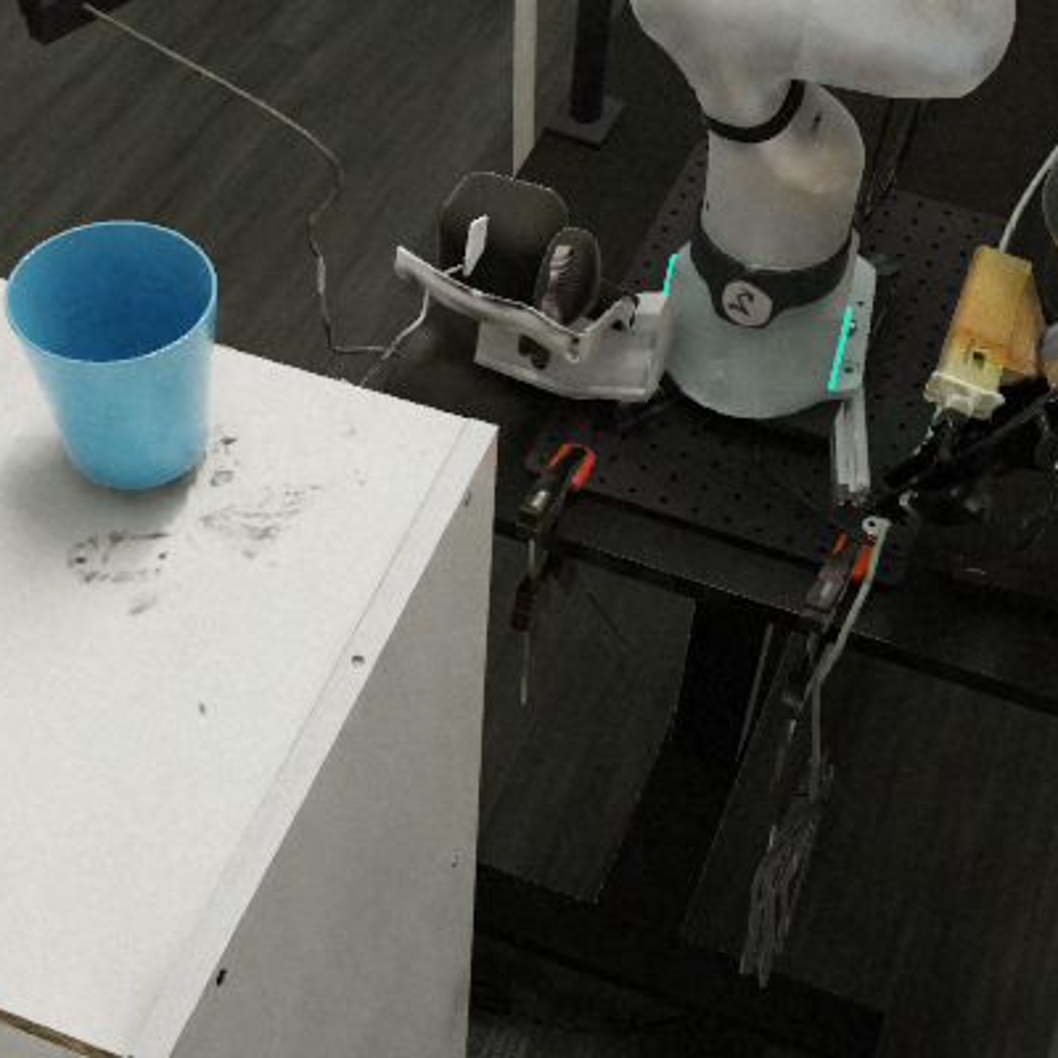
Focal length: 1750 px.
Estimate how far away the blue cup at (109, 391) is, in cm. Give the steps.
Physical span ≈ 10.2 cm
Edge pixels: (109, 222), (109, 486)
Span in the image = 486 - 222 = 264 px
Depth = focal length · physical span / span in the image = 1750 · 10.2 / 264 = 67.6 cm
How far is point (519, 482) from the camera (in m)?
1.39
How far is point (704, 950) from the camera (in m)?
1.97
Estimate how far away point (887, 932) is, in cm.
213.2
